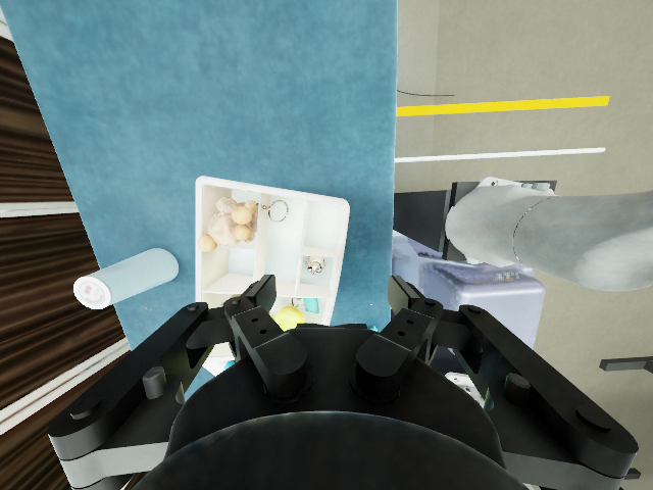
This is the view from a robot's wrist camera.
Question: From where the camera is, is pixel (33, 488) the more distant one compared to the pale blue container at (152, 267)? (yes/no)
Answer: yes

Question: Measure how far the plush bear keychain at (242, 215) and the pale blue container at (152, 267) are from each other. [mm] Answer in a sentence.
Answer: A straight line from the plush bear keychain at (242, 215) to the pale blue container at (152, 267) would be 359 mm long.

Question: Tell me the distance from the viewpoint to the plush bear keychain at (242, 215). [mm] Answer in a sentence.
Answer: From the viewpoint of this photo, the plush bear keychain at (242, 215) is 182 mm away.

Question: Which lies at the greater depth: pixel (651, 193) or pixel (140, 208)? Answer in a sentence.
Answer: Comparing pixel (140, 208) and pixel (651, 193), the more distant object is pixel (140, 208).

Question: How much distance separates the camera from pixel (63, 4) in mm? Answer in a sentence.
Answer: The estimated depth of pixel (63, 4) from the camera is 336 mm.

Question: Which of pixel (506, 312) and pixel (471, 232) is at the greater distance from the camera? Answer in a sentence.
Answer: Of pixel (506, 312) and pixel (471, 232), the more remote from the camera is pixel (506, 312).

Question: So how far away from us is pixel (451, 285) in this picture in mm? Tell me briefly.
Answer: The camera sees pixel (451, 285) at a depth of 478 mm.

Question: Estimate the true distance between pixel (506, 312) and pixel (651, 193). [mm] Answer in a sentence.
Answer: The vector from pixel (506, 312) to pixel (651, 193) has a length of 360 mm.

